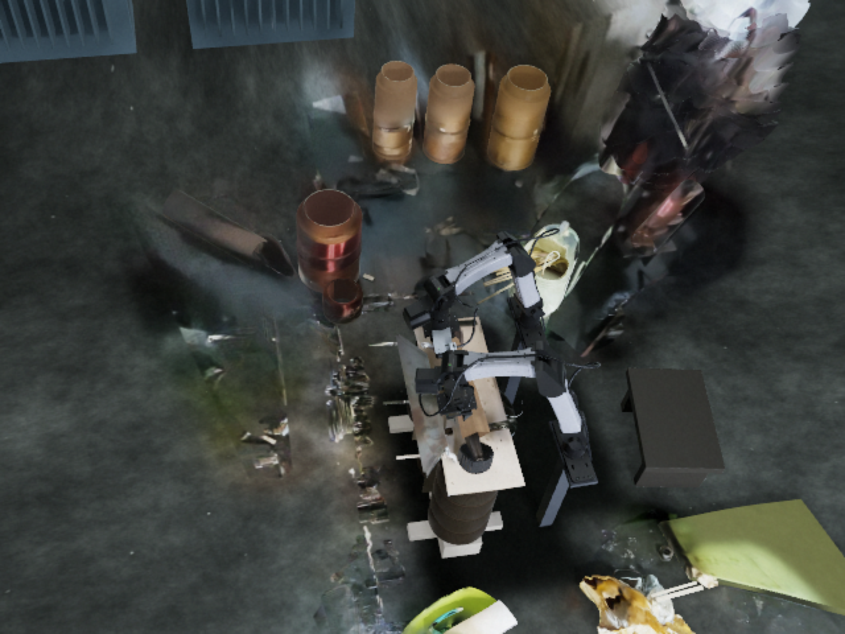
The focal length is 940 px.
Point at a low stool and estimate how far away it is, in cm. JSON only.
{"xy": [683, 423], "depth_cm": 306.0}
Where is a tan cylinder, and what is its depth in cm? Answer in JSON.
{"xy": [445, 110], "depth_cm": 375.1}
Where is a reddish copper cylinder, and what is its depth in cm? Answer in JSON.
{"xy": [334, 254], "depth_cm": 332.8}
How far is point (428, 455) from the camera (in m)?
2.57
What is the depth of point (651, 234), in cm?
367.4
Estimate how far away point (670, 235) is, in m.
3.76
